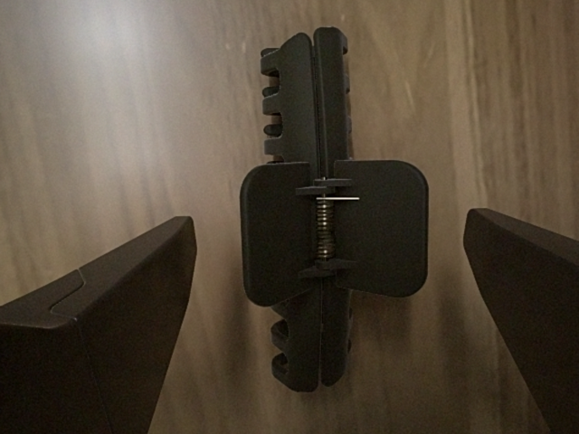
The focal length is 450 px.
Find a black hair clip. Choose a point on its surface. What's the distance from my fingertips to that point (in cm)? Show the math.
Where the fingertips would meet: pixel (329, 232), depth ≈ 11.2 cm
Black hair clip: pixel (382, 230), depth ≈ 11.1 cm
Ahead = object depth − fingertip depth = 11.1 − 11.2 = -0.1 cm
Right of the fingertips ≈ 1.3 cm
Down from the fingertips ≈ -0.1 cm
Distance = √(ahead² + right² + down²) = √((-0.1)² + 1.3² + (-0.1)²) = 1.3 cm
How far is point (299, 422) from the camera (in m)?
0.17
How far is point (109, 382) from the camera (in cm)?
6.9
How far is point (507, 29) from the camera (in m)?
0.16
